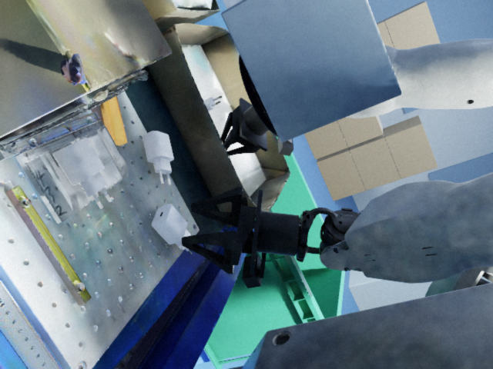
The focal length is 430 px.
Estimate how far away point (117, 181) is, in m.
0.55
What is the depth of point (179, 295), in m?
0.74
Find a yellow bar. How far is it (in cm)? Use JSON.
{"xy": [81, 294], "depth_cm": 43.8}
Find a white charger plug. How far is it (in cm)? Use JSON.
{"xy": [176, 224], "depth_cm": 59.7}
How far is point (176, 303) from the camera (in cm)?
72.1
